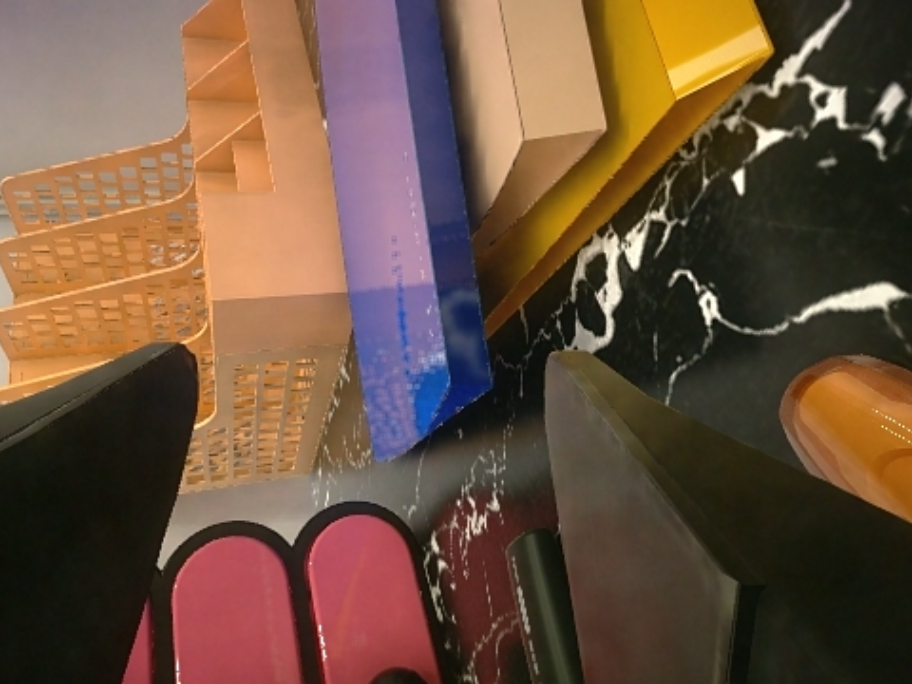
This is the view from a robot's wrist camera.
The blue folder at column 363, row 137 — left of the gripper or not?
Yes.
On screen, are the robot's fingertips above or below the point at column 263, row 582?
Above.
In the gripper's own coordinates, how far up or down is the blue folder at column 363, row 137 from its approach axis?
Up: 5.6 cm.
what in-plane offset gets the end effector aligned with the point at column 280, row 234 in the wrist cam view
Left: 8.9 cm; up: 0.2 cm.
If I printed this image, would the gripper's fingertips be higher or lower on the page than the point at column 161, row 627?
Higher.
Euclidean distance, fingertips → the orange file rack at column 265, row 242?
32.1 cm.
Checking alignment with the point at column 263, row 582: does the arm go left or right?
Left.
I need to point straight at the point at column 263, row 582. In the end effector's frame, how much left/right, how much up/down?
Left: 7.1 cm; down: 14.4 cm.
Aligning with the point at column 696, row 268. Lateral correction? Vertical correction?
Right: 6.5 cm; up: 2.1 cm.
